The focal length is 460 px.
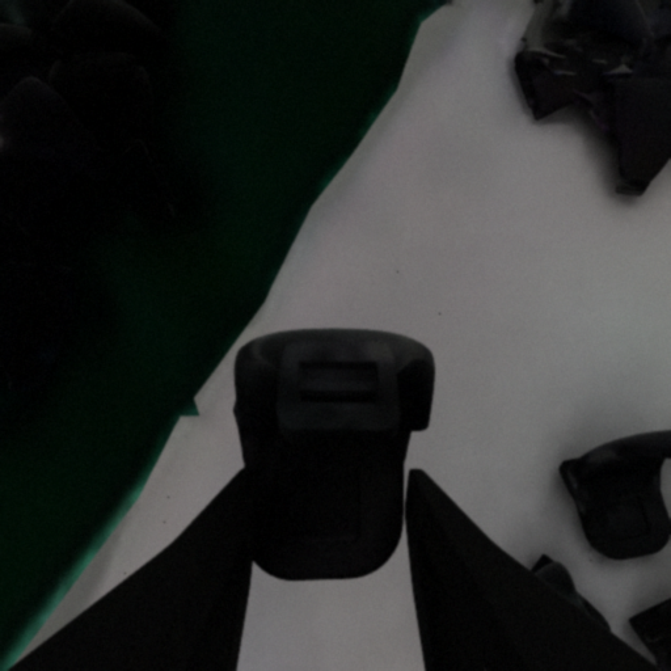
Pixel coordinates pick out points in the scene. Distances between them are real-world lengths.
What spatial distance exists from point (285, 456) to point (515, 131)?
0.231 meters

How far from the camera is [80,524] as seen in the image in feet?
0.673

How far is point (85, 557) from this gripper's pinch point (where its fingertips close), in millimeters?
157

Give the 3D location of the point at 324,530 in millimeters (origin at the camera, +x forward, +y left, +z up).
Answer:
(107, 3, -46)

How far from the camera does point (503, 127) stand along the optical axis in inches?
9.95

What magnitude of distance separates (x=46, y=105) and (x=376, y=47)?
0.179 metres

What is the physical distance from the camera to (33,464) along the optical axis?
0.692 ft

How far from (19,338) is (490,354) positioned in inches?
8.56

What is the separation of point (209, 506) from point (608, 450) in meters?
0.157

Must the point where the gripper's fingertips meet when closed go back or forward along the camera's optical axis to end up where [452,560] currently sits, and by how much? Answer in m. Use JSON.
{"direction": "back", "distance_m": 0.036}

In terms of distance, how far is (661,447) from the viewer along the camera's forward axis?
158mm

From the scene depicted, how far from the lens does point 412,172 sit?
0.807 feet

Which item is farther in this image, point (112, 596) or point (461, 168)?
point (461, 168)

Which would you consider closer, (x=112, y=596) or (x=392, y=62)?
(x=112, y=596)

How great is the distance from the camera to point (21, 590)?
199 millimetres

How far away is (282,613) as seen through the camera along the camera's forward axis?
0.196m

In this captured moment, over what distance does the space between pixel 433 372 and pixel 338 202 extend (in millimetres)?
178

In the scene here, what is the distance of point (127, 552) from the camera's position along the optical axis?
201mm

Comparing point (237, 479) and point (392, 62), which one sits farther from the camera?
point (392, 62)

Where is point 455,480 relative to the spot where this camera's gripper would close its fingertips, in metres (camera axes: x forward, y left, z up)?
(0.100, -0.056, -0.030)

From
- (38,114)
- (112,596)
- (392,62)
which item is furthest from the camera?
(392,62)

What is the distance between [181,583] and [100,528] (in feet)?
0.571

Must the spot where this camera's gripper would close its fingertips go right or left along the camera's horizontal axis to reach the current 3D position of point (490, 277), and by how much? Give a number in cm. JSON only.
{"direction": "right", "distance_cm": 8.0}

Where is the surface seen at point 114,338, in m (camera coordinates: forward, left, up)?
(0.225, 0.109, -0.002)

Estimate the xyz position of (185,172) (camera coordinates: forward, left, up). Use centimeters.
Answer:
(24.7, 8.1, 8.8)

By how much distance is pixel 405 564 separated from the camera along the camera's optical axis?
0.201 metres

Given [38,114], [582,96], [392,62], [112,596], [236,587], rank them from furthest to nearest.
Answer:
[392,62], [582,96], [38,114], [236,587], [112,596]
